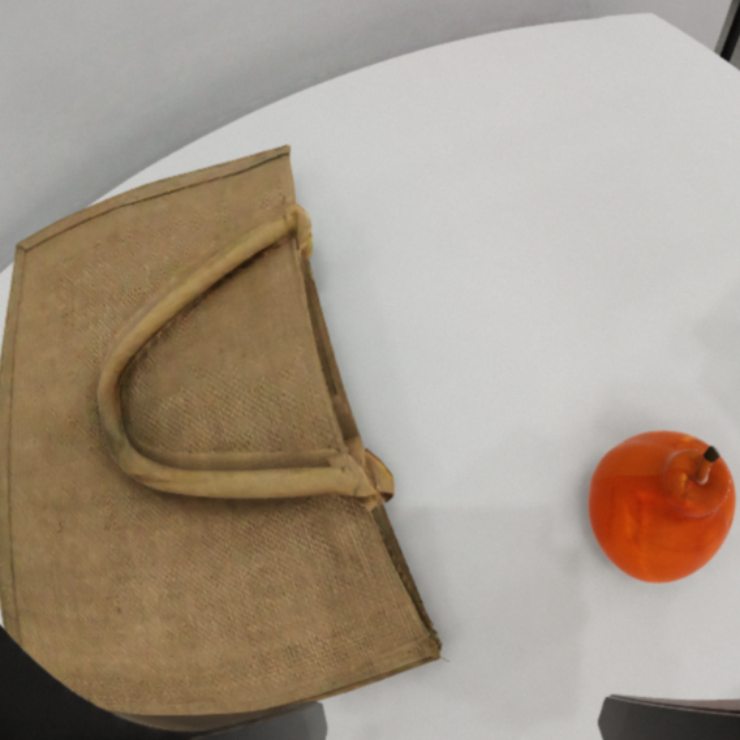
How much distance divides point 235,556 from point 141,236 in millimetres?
246

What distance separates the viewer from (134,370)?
28.6 centimetres

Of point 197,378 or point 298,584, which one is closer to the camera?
point 298,584

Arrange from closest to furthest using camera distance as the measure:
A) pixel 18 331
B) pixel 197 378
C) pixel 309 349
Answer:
pixel 309 349, pixel 197 378, pixel 18 331

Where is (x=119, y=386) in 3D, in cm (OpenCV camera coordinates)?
(-15.8, 0.7, 27.5)

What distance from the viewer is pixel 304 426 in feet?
0.789

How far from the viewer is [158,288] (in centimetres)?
30.8

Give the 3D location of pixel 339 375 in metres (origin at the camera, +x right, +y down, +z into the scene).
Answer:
(-0.019, 0.004, 0.295)

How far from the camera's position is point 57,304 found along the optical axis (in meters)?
0.319

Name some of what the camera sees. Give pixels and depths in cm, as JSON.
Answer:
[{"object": "orange fruit", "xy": [675, 526], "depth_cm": 17.5}, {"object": "brown bag", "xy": [201, 503], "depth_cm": 24.3}]

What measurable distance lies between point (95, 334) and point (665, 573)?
0.378 meters

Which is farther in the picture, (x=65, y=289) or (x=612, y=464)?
(x=65, y=289)

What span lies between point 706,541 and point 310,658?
0.202 metres

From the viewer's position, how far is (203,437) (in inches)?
10.11

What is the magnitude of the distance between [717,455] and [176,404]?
0.278 m

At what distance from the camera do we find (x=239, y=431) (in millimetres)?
251

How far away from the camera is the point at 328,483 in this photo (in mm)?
215

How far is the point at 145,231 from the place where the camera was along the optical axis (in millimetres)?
333
